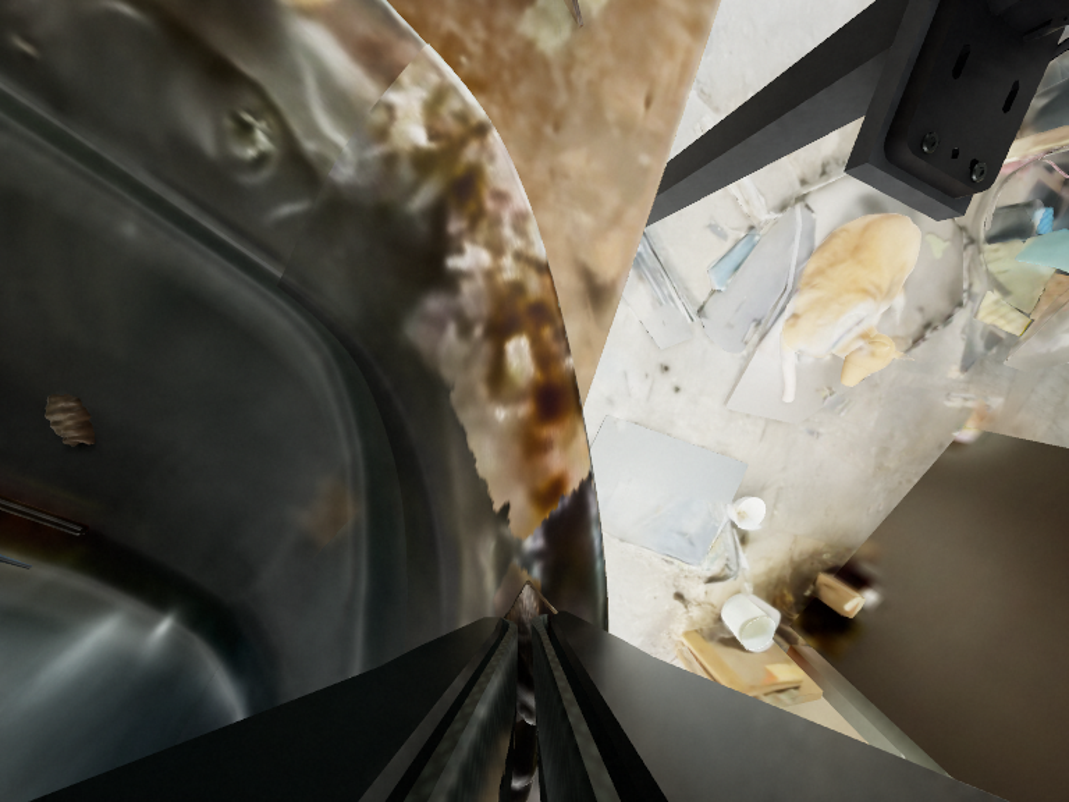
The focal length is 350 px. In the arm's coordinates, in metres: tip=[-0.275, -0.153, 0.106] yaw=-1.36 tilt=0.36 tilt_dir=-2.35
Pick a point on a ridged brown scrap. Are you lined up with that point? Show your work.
Ridged brown scrap: pixel (73, 421)
Going straight down, the gripper lands at: (521, 624)
Gap right in the picture ≈ -0.112 m
Gap up in the picture ≈ 0.029 m
Picture right, in the arm's axes = (cos(yaw), sin(yaw)) = (cos(-1.36), sin(-1.36)) = (0.209, -0.978)
Picture up, in the arm's axes = (-sin(yaw), cos(yaw)) = (0.978, 0.209)
Move = gap right × picture right + gap up × picture up = -0.112 × (0.209, -0.978) + 0.029 × (0.978, 0.209) = (0.005, 0.116) m
New position = tip + move = (-0.275, -0.153) + (0.005, 0.116) = (-0.270, -0.037) m
Length of the move = √(0.005² + 0.116²) = 0.116 m
Lined up (within 0.02 m)? 0.116 ≥ 0.02, so no
